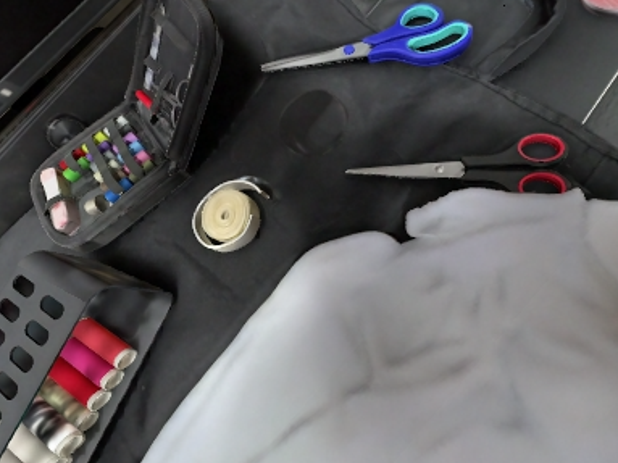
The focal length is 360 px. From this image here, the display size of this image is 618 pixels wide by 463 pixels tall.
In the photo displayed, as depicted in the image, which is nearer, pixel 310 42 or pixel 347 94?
pixel 347 94

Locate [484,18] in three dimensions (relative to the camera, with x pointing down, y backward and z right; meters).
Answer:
(-0.215, -0.339, 0.180)

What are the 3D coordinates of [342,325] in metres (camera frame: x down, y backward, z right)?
(0.066, -0.254, 0.027)

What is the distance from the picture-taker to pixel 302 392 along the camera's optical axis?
247mm

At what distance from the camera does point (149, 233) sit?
35.4 centimetres

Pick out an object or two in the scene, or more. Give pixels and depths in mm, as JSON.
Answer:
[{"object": "white cloth", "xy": [475, 454], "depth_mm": 194}, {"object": "thread spool box", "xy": [47, 283], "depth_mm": 277}, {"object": "pink disc", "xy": [604, 0], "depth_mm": 291}, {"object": "blue scissors", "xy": [402, 41], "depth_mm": 337}, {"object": "black sewing kit case", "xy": [179, 33], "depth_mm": 330}]

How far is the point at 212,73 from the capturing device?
297 mm

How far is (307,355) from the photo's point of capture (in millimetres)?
255

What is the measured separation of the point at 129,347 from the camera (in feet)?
1.044

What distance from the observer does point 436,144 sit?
30.3 centimetres

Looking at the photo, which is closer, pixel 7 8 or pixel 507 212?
pixel 507 212

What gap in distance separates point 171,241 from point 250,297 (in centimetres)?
8.9

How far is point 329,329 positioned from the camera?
10.03 inches

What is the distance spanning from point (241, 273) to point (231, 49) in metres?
0.232

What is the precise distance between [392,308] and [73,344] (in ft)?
0.858

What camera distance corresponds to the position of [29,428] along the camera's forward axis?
0.302 metres

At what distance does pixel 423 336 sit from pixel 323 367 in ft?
0.234

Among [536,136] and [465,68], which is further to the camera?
[465,68]
